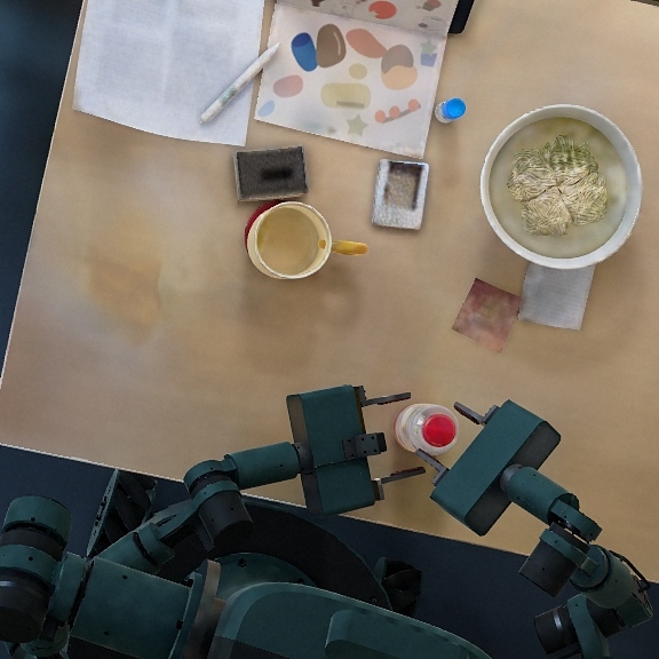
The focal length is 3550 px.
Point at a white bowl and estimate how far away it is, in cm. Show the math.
Location: (625, 208)
Opposite edges: (505, 129), (622, 245)
Apparent size = sqrt((622 - 505)^2 + (245 - 129)^2) = 165 px
Physical size ≈ 20.7 cm
Distance from the camera = focal length * physical size / apparent size = 3550 * 20.7 / 165 = 445.4 cm
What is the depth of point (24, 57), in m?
5.17
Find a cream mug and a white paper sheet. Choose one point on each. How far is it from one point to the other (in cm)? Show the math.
Cream mug: pixel (285, 247), depth ≈ 447.2 cm
White paper sheet: pixel (156, 93), depth ≈ 445.4 cm
Difference in the image plane ≈ 25.2 cm
Depth difference = 447.2 - 445.4 = 1.8 cm
Straight-line distance = sqrt(difference in the image plane^2 + depth difference^2) = sqrt(25.2^2 + 1.8^2) = 25.3 cm
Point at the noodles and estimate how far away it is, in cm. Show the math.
Location: (546, 217)
Opposite edges: (524, 227), (566, 207)
Apparent size = sqrt((566 - 524)^2 + (227 - 207)^2) = 47 px
Physical size ≈ 5.9 cm
Distance from the camera = focal length * physical size / apparent size = 3550 * 5.9 / 47 = 445.6 cm
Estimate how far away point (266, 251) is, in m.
4.47
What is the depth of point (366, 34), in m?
4.50
